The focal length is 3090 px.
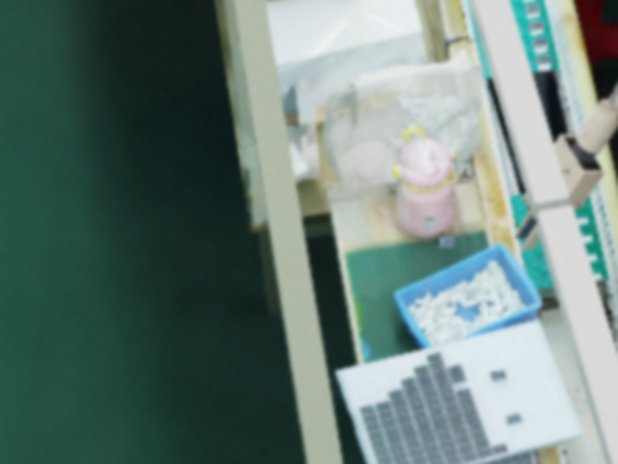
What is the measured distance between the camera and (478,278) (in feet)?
15.62

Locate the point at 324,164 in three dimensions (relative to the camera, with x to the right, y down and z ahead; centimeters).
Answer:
(2.5, -10.9, 499.0)

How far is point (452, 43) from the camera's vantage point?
200.17 inches

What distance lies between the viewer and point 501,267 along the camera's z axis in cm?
477.7

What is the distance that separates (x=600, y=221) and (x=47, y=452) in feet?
4.00

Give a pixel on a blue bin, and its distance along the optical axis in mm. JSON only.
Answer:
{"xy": [480, 259], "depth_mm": 4749}

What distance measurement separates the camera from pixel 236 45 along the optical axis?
457.3 centimetres

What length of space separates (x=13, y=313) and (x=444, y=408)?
1380mm

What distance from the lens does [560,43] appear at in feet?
16.64

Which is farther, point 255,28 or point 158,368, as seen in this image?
point 158,368

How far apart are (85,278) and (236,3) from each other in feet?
6.24

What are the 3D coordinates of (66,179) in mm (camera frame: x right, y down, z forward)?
(-463, -100, 5892)

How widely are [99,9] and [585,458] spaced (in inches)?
71.77

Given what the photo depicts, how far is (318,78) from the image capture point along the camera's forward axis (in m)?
4.92

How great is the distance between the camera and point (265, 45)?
3874mm

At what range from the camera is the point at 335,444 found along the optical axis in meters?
3.52

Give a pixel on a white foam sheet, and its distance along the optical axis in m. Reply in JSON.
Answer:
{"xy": [530, 374], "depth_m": 4.592}
